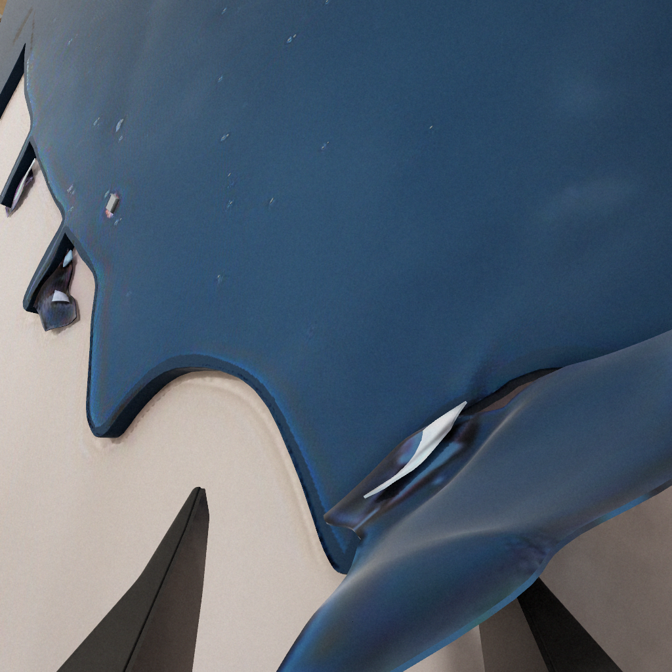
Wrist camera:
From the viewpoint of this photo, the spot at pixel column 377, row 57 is 0.262m away.
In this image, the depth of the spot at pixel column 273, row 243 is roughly 0.277m.
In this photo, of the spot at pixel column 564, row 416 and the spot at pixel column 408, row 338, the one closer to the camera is the spot at pixel column 564, row 416.
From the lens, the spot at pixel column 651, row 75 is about 0.178m away.
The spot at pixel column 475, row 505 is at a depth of 0.113m.
